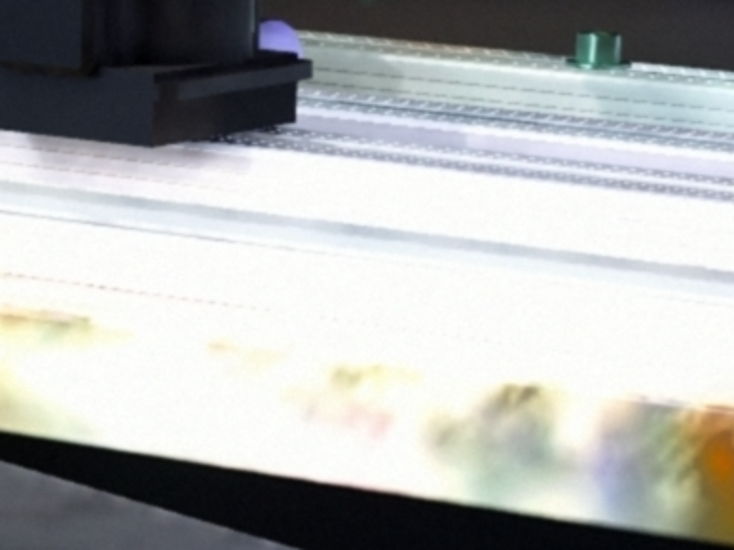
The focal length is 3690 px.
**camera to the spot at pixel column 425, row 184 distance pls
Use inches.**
32.7 inches.

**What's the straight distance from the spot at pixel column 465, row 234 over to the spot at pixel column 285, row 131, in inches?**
2.9 inches.

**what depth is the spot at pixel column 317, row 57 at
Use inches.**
42.5 inches.

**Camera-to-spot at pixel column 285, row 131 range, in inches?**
34.8 inches.

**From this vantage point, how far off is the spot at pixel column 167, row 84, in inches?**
32.8 inches.

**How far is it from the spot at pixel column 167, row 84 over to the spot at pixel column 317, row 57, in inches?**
9.8 inches.

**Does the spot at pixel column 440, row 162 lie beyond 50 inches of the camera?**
No.

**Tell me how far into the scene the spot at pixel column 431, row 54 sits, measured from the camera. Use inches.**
42.1 inches.

